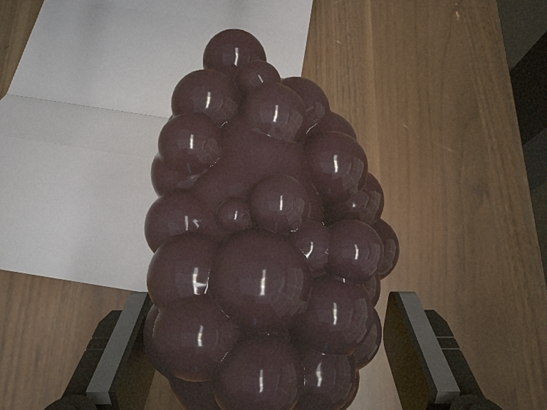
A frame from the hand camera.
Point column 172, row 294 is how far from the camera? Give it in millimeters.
I'd estimate 98 mm.
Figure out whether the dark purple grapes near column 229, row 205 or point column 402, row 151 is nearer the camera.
The dark purple grapes near column 229, row 205 is in front.
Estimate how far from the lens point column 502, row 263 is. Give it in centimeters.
Looks like 29.4 cm.
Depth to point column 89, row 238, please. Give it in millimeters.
Estimated at 248 mm.
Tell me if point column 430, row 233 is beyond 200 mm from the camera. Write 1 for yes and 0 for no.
1
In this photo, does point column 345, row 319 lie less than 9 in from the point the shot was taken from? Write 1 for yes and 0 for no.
1
